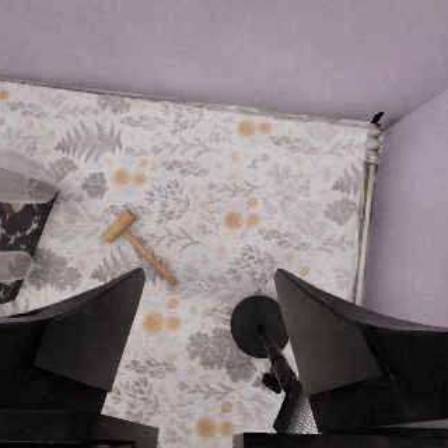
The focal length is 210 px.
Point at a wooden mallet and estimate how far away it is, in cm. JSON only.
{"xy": [119, 227], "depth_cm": 43.1}
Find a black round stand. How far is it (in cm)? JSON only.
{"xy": [266, 325], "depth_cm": 40.3}
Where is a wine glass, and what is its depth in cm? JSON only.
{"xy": [6, 167], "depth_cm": 28.5}
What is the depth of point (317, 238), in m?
0.434
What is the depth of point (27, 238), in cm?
44.7
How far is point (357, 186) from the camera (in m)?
0.440
